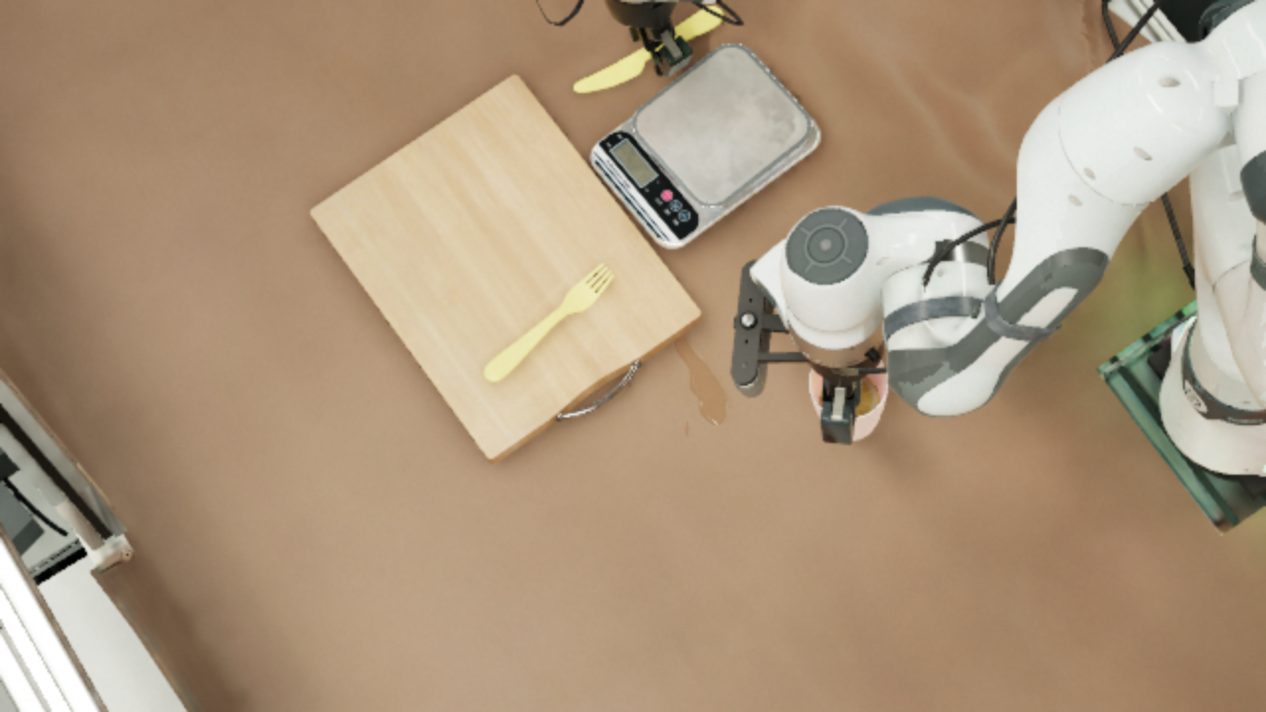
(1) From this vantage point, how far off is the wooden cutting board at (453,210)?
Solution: ~3.04 m
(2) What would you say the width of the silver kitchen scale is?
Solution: ~0.20 m
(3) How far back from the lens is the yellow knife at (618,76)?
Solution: ~3.09 m
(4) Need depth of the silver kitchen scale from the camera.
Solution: ~3.02 m
